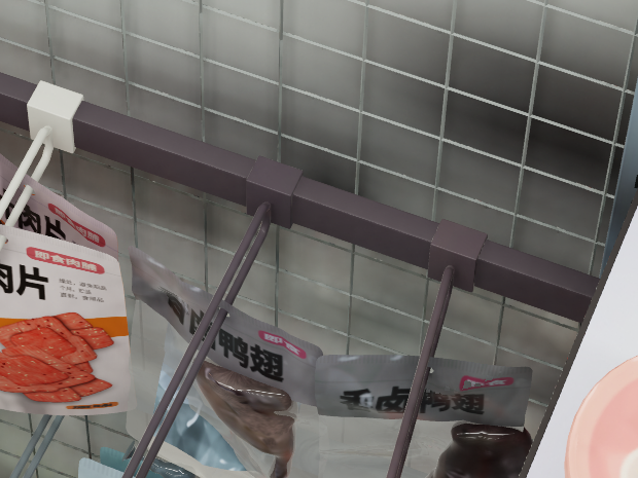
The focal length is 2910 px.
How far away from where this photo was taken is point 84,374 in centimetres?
177.3

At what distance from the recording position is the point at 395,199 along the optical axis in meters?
1.76

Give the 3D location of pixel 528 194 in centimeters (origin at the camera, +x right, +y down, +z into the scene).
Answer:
(12.2, -2.6, 169.8)

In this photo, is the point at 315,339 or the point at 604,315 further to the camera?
the point at 315,339

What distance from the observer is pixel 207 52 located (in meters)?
1.71

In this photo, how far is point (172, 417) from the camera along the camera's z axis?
161.3 cm

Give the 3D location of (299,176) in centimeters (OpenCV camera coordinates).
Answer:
(-1.1, -3.6, 166.6)

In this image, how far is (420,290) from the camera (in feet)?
6.00

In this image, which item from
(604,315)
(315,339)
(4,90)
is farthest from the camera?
(315,339)

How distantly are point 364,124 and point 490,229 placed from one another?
0.10 m

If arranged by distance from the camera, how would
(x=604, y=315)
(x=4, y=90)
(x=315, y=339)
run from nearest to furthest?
(x=604, y=315) < (x=4, y=90) < (x=315, y=339)

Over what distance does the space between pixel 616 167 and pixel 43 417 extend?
1.560ft

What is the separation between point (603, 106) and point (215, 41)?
0.24 metres

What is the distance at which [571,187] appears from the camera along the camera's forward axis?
1675 millimetres

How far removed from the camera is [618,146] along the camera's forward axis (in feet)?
5.31

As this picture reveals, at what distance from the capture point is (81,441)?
7.200 feet

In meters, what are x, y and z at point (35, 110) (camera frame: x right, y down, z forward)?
(-0.165, -0.075, 1.690)

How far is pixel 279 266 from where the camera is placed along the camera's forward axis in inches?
73.77

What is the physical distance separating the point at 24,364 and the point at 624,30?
452mm

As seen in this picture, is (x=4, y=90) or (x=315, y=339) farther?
(x=315, y=339)

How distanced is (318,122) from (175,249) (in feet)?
0.72

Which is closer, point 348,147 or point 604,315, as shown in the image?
point 604,315

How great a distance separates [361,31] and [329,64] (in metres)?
0.04
